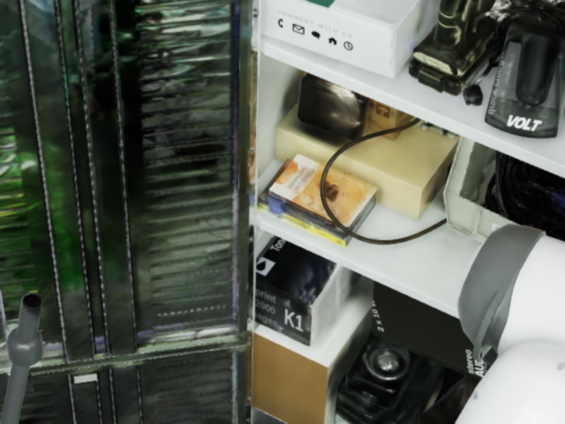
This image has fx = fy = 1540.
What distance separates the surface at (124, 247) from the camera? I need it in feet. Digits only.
6.7

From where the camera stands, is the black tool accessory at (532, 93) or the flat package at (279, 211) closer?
black tool accessory

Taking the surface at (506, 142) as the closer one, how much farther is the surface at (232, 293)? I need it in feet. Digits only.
1.4

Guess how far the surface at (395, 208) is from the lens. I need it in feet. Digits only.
7.0

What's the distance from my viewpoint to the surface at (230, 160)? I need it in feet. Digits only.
6.5

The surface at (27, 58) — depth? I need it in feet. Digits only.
5.9

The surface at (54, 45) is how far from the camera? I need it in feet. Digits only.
5.8

